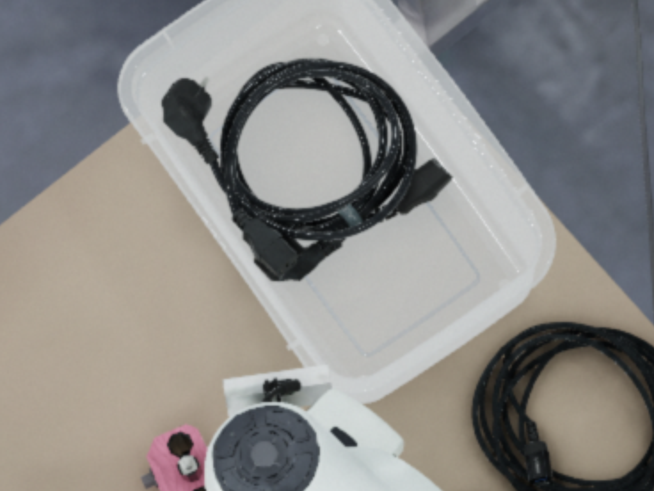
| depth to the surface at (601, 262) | 314 centimetres |
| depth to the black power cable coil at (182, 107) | 222 centimetres |
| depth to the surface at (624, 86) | 320 centimetres |
